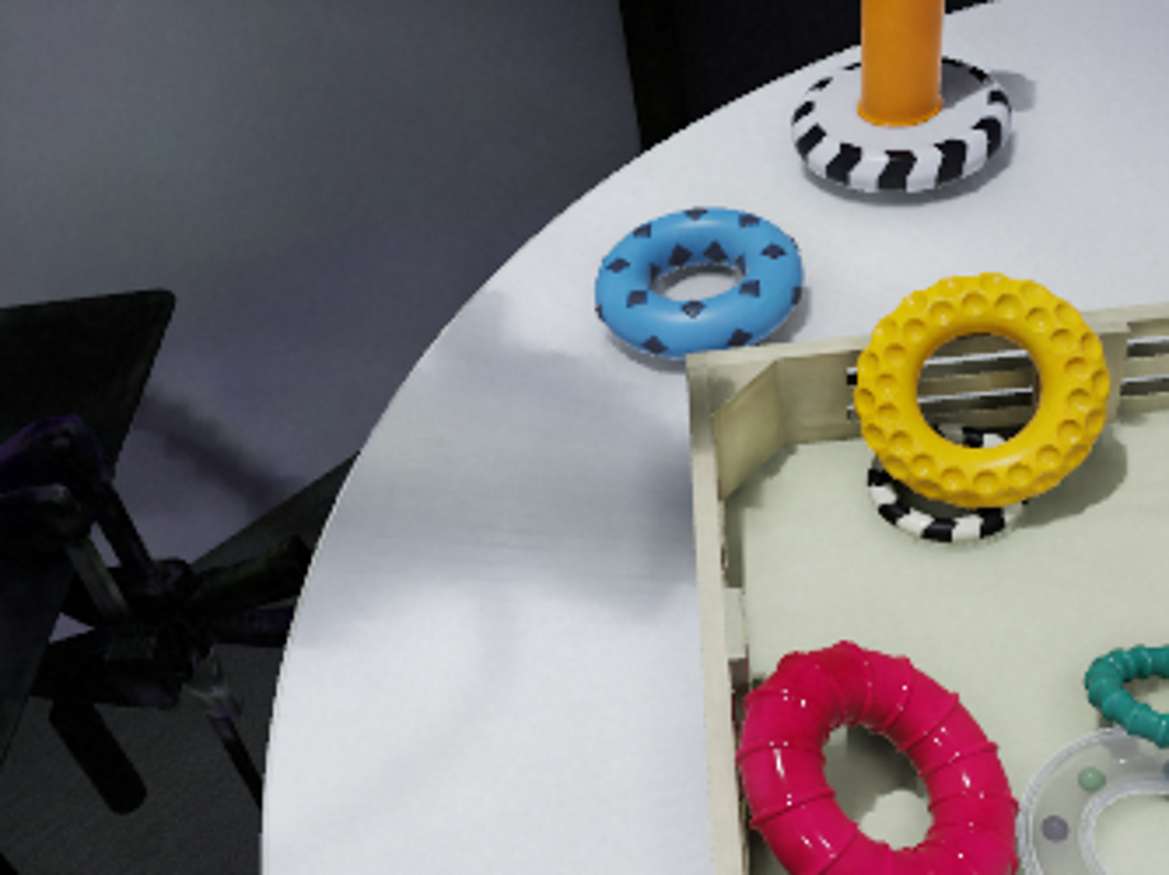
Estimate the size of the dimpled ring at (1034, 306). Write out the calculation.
Real size ≈ 8.7 cm
Edge pixels: (981, 273), (981, 506)
Size in pixels = 506 - 273 = 233 px
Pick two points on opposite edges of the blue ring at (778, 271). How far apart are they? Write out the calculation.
Real size ≈ 9.5 cm
Edge pixels: (595, 302), (801, 261)
Size in pixels = √((801 - 595)² + (302 - 261)²) = 210 px
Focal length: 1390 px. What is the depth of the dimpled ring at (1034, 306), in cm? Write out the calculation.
Distance from the camera = focal length · real size / size in pixels = 1390 · 8.7 / 233 = 51.9 cm
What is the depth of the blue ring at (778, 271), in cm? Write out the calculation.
Distance from the camera = focal length · real size / size in pixels = 1390 · 9.5 / 210 = 62.9 cm
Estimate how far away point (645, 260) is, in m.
0.67
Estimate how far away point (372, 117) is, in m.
1.95
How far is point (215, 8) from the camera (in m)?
1.74
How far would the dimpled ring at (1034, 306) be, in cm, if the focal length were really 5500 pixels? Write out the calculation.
Distance from the camera = focal length · real size / size in pixels = 5500 · 8.7 / 233 = 205.4 cm
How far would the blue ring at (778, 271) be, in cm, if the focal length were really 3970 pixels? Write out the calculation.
Distance from the camera = focal length · real size / size in pixels = 3970 · 9.5 / 210 = 179.6 cm
